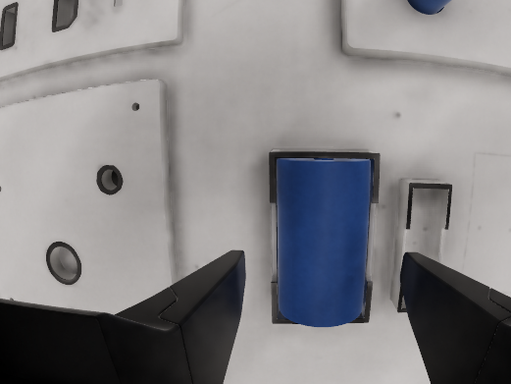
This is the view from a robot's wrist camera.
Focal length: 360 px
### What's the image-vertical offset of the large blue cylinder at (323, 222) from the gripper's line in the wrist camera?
Up: 13mm.

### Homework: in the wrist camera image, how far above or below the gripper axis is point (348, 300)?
Down: 16mm.

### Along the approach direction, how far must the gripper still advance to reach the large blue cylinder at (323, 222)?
7mm.

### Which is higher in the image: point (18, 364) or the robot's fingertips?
The robot's fingertips.

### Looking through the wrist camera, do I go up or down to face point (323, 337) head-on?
Down.

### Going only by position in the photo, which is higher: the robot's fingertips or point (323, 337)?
The robot's fingertips.

